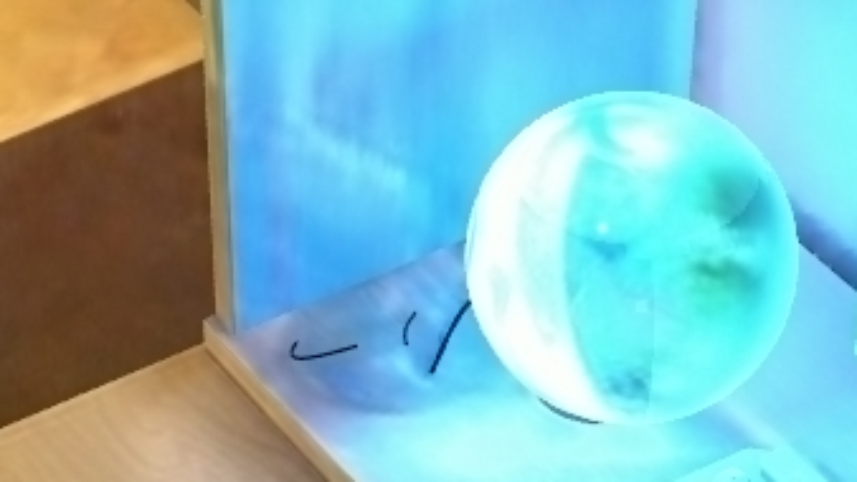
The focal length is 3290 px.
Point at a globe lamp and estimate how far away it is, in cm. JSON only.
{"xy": [665, 239], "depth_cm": 136.8}
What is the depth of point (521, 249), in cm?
139.3
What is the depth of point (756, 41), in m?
1.56
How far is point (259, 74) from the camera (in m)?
1.43
